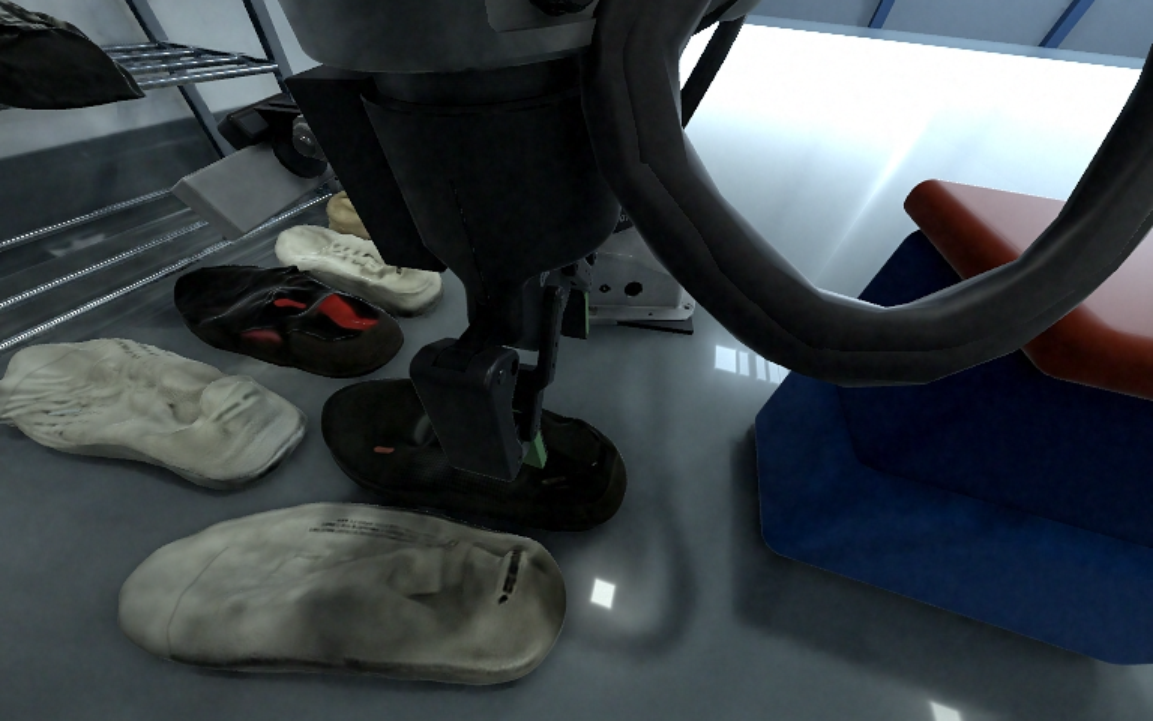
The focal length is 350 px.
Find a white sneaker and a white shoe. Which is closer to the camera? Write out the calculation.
White sneaker: pixel (170, 418), depth ≈ 29.7 cm
White shoe: pixel (242, 619), depth ≈ 19.5 cm
Comparison: 19.5 < 29.7
Closer: white shoe
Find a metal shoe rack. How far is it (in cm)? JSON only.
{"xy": [173, 65], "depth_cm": 40.5}
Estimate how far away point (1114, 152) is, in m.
0.076
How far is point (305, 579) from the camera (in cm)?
22.0
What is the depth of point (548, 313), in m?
0.141
